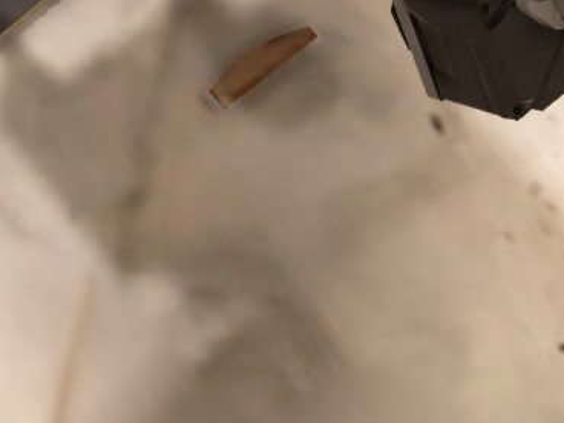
Q: distance camera pixel x=158, y=413
Report lengths in cm.
A: 31.6cm
Q: Estimate the distance between the camera and the wood shaving located at x=273, y=59. Report lengths in cm.
A: 35.3cm
Q: How far from the camera would you say pixel x=429, y=25 is in cm?
A: 22.1cm
